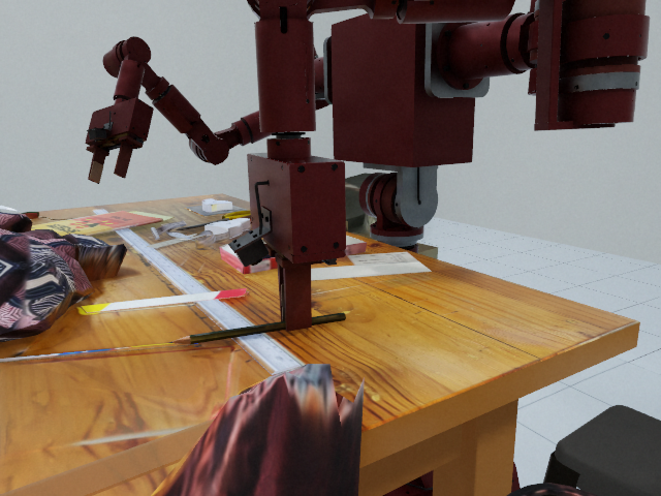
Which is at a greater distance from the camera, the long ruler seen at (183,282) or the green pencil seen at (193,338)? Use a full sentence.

For the long ruler seen at (183,282) versus the green pencil seen at (193,338), the deeper object is the long ruler.

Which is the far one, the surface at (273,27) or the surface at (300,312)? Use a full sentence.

Given the surface at (273,27) and the surface at (300,312), the farther one from the lens is the surface at (300,312).

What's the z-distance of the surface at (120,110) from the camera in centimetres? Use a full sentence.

Along the camera's viewing axis, the surface at (120,110) is 99.0 cm out.

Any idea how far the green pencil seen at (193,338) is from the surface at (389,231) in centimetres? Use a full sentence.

The estimated distance from the surface at (389,231) to the green pencil seen at (193,338) is 72.3 cm.

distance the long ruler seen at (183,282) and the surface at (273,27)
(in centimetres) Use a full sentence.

The distance separating the long ruler seen at (183,282) and the surface at (273,27) is roughly 33.3 cm.

